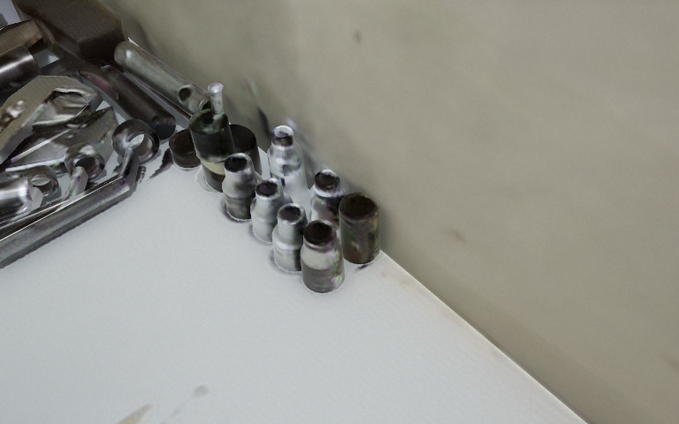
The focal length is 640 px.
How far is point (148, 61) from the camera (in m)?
0.435
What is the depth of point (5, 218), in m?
0.370
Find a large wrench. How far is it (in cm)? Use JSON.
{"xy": [62, 108], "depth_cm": 41.7}
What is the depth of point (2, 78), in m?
0.439
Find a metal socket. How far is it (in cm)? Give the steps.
Location: (322, 256)
Opposite edges: (300, 258), (342, 254)
Span in pixels = sqrt((342 - 300)^2 + (258 - 254)^2) = 42 px
Real span: about 2.2 cm
Depth = focal length * real span / span in pixels = 640 * 2.2 / 42 = 33.5 cm
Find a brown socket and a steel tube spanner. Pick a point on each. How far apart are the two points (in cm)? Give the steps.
Brown socket: pixel (367, 249), depth: about 34.7 cm
Steel tube spanner: pixel (145, 67), depth: about 43.3 cm
Difference across the image: about 18.9 cm
Depth difference = 43.3 - 34.7 = 8.6 cm
Distance = sqrt(difference across the image^2 + depth difference^2) = sqrt(18.9^2 + 8.6^2) = 20.8 cm
